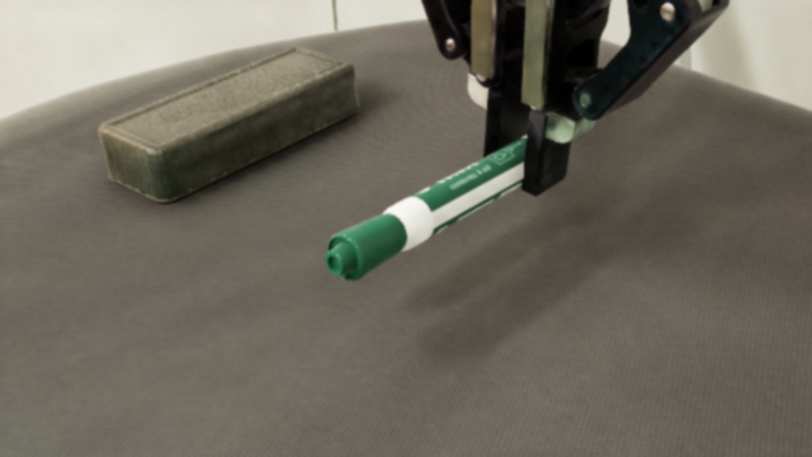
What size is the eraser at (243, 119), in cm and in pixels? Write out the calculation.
True span ≈ 13.4 cm
Edges: (108, 175), (356, 74)
Span in pixels = √((356 - 108)² + (175 - 74)²) = 268 px
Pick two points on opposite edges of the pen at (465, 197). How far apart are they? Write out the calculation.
True span ≈ 1.6 cm
Edges: (453, 174), (473, 211)
Span in pixels = √((473 - 453)² + (211 - 174)²) = 42 px
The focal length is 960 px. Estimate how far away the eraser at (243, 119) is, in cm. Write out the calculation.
Distance = focal length · true span / span in pixels = 960 · 13.4 / 268 = 48.0 cm
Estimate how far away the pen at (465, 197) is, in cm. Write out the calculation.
Distance = focal length · true span / span in pixels = 960 · 1.6 / 42 = 36.6 cm
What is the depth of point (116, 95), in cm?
55.4
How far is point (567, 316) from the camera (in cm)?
35.3
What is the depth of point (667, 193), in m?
0.42
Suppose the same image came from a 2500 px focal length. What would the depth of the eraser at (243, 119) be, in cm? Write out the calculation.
Distance = focal length · true span / span in pixels = 2500 · 13.4 / 268 = 125.0 cm
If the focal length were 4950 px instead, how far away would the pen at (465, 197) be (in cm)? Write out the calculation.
Distance = focal length · true span / span in pixels = 4950 · 1.6 / 42 = 188.6 cm
